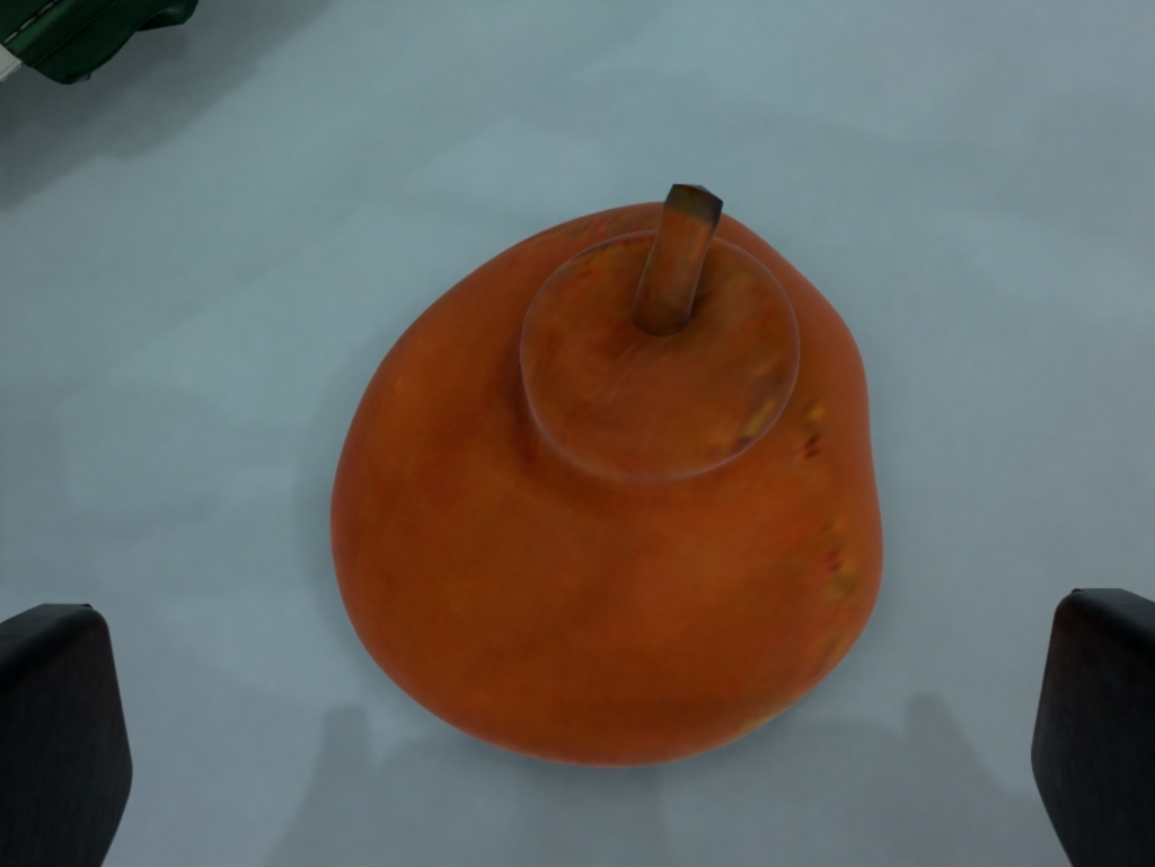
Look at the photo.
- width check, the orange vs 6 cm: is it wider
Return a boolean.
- True
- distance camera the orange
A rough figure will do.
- 14 cm
